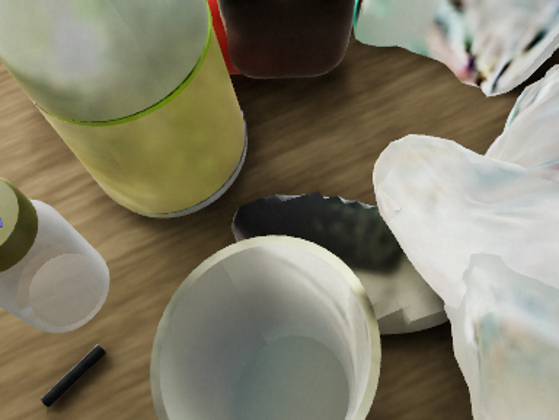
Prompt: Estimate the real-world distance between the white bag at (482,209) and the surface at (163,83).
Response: 0.112 m

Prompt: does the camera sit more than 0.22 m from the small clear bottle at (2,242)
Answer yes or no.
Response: yes

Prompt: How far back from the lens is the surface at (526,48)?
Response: 0.348 m

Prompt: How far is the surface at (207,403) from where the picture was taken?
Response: 0.286 m

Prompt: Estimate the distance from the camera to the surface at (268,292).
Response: 0.289 m

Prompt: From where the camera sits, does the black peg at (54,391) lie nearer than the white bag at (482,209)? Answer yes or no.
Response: no

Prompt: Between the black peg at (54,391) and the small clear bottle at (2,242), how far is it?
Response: 0.088 m

